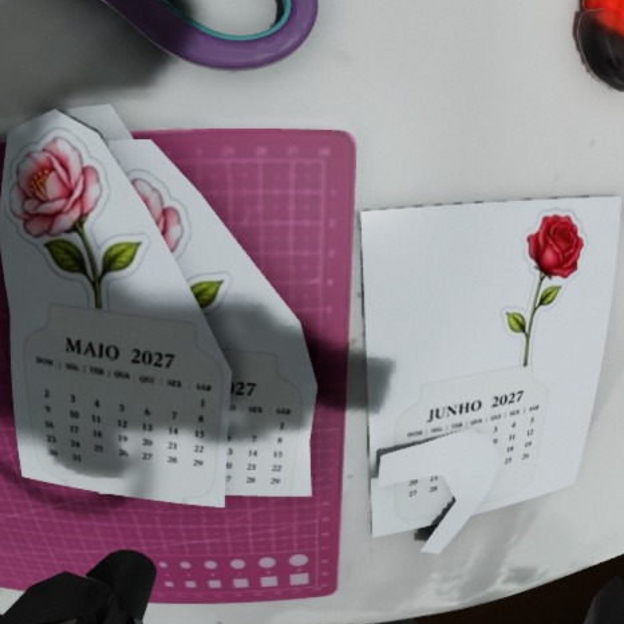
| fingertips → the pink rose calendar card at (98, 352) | 11.6 centimetres |
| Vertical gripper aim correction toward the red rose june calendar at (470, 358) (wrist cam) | up |
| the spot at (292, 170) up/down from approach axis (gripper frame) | up by 9.6 centimetres |
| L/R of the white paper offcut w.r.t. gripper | right |
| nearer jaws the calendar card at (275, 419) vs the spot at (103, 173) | the calendar card at (275, 419) |
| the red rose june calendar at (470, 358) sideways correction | right by 4.2 centimetres |
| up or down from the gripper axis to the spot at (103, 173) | up |
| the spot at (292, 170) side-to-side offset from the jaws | left by 2.4 centimetres |
